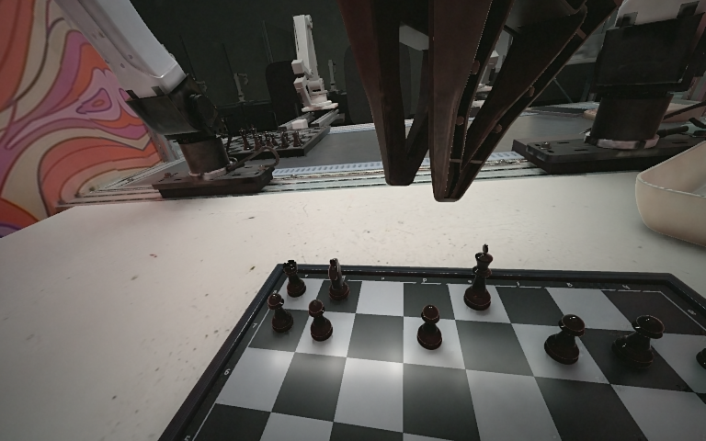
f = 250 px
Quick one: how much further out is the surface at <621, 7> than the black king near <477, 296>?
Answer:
12.6 centimeters.
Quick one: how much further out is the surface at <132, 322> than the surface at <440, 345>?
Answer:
6.4 centimeters.
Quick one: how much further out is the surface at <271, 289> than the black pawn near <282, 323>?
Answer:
3.3 centimeters.
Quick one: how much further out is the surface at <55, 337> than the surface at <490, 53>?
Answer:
11.5 centimeters.
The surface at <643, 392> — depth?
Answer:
9.8 centimeters.
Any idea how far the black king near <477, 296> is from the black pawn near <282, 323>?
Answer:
10.7 centimeters.
